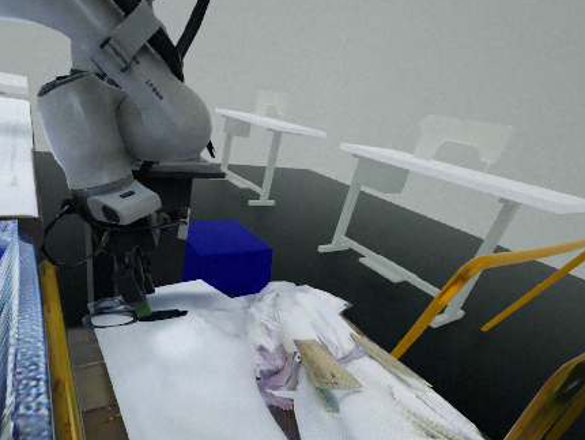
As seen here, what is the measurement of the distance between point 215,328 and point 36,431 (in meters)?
0.427

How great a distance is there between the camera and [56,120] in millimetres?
355

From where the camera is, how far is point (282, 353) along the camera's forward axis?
0.483 meters

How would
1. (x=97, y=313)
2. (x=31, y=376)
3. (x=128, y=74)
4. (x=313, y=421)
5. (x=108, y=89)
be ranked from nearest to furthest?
(x=31, y=376) < (x=128, y=74) < (x=313, y=421) < (x=108, y=89) < (x=97, y=313)

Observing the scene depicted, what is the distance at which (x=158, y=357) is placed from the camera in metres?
0.436

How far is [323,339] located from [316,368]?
9.1 cm

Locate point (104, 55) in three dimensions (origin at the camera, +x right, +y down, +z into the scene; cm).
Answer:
(-20.3, -17.4, 33.4)

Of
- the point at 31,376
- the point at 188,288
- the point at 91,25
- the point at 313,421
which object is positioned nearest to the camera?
the point at 31,376

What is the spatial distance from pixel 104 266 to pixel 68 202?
0.782m

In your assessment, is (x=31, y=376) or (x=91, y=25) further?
(x=91, y=25)

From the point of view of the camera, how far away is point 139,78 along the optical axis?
0.361 m

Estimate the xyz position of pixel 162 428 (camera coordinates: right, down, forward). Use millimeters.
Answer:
(-158, 252, 342)

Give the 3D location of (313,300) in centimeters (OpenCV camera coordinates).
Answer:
(3.4, 15.5, 60.9)

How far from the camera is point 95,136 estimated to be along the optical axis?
1.238ft

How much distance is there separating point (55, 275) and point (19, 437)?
0.330 meters

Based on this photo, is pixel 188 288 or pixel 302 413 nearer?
pixel 302 413

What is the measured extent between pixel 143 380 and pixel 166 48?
16.57 inches

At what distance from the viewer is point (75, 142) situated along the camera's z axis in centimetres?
36.6

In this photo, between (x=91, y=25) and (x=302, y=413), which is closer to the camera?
(x=91, y=25)

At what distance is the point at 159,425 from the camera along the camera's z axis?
0.344 metres

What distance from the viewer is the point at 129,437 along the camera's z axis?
1.054 feet

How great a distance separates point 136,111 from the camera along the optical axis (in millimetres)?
408

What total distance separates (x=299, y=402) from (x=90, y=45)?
0.484 m
